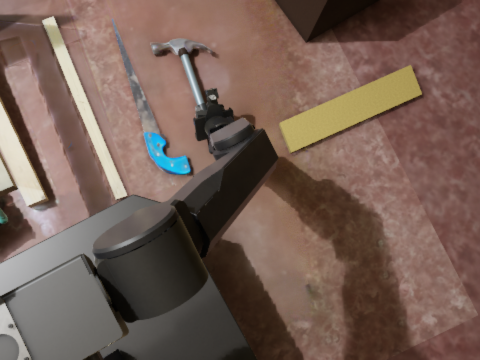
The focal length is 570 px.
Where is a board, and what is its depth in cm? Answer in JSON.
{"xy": [309, 133], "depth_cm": 150.4}
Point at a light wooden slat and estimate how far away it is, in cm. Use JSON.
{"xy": [114, 180], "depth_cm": 144.3}
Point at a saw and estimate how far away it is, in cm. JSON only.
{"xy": [159, 142], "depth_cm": 146.7}
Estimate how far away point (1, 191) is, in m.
1.074
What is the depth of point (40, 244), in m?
1.152
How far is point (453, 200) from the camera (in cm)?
150.5
